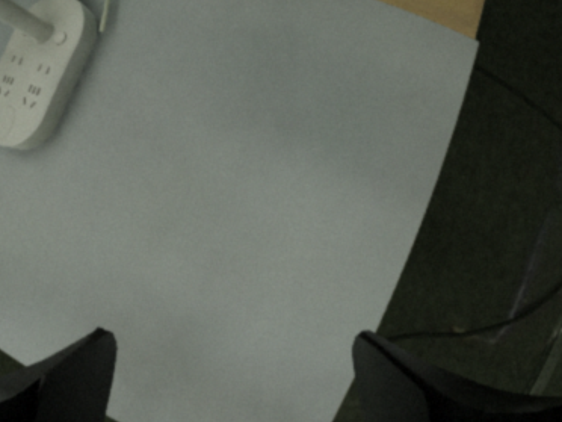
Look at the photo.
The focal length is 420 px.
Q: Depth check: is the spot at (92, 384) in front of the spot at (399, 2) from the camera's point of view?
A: Yes.
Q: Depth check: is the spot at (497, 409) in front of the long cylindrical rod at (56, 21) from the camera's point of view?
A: Yes.
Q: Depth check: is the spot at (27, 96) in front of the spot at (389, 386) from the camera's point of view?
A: No.
